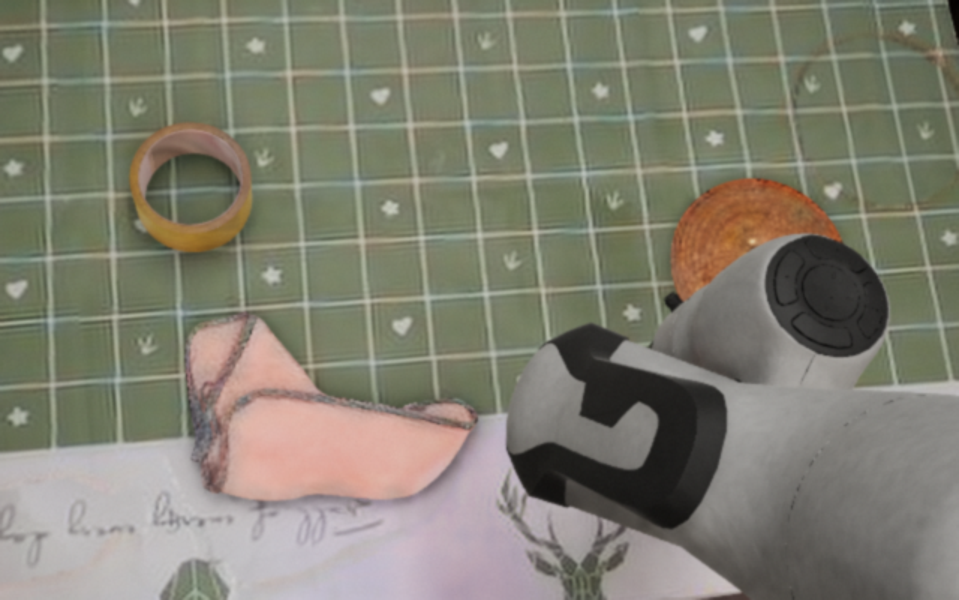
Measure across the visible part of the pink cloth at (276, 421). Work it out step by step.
Actual span ≈ 19.8 cm
Edge pixels: (187, 384), (427, 484)
Span in pixels = √((427 − 187)² + (484 − 384)²) = 260 px
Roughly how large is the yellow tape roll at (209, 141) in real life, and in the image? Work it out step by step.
Actual span ≈ 10.0 cm
Edge pixels: (190, 123), (190, 251)
Span in pixels = 251 − 123 = 128 px
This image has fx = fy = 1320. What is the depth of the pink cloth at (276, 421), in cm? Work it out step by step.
Depth = focal length × actual span / span in pixels = 1320 × 19.8 / 260 = 100.5 cm
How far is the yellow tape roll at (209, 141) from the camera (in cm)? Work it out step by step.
Depth = focal length × actual span / span in pixels = 1320 × 10.0 / 128 = 103.1 cm
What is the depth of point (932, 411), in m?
0.438
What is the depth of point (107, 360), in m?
1.012
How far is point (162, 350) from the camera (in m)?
1.020
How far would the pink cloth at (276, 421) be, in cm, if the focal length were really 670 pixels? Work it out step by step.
Depth = focal length × actual span / span in pixels = 670 × 19.8 / 260 = 51.0 cm
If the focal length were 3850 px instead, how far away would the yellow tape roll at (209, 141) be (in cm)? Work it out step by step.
Depth = focal length × actual span / span in pixels = 3850 × 10.0 / 128 = 300.8 cm
